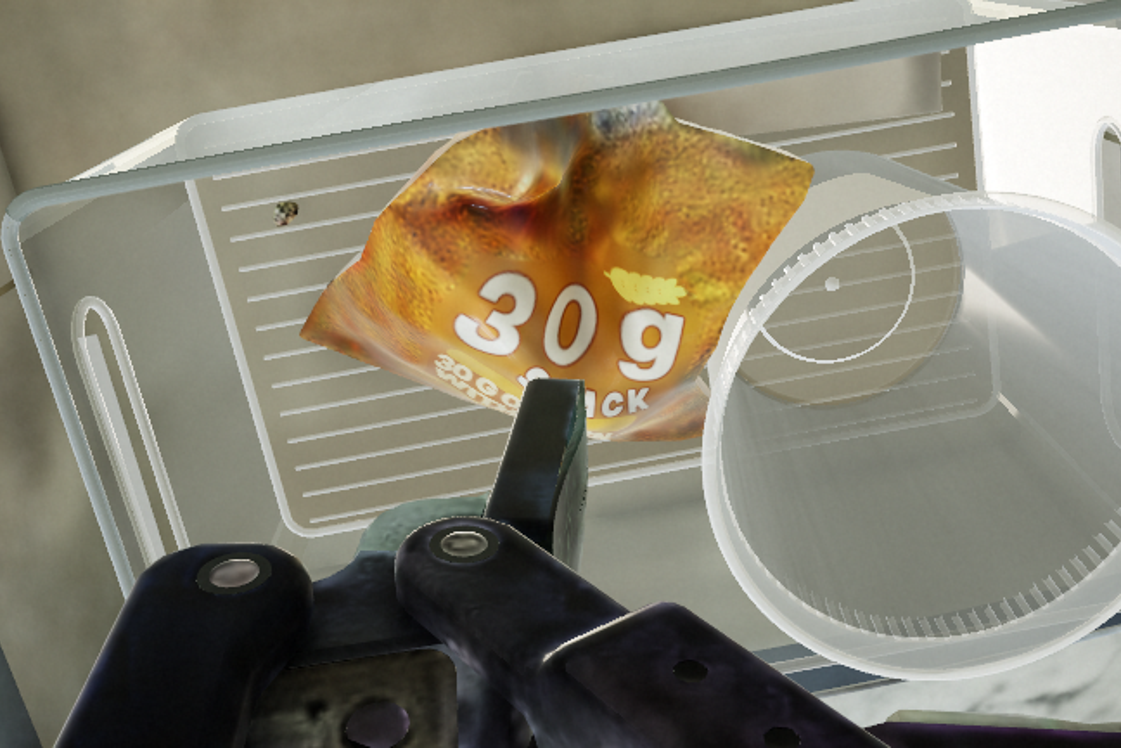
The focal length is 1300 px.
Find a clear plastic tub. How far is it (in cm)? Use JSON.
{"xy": [1031, 374], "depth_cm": 36.9}
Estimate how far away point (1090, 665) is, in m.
0.483
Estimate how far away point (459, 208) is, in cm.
32.4
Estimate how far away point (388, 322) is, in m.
0.352
